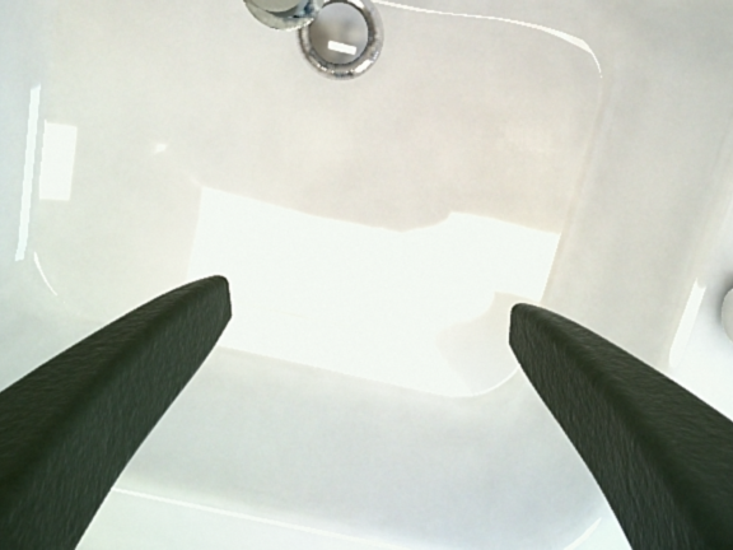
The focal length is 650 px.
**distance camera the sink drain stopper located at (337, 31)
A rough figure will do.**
approximately 41 cm

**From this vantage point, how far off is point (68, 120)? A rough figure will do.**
approximately 43 cm

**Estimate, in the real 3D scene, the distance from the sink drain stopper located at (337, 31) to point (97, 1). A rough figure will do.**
approximately 15 cm

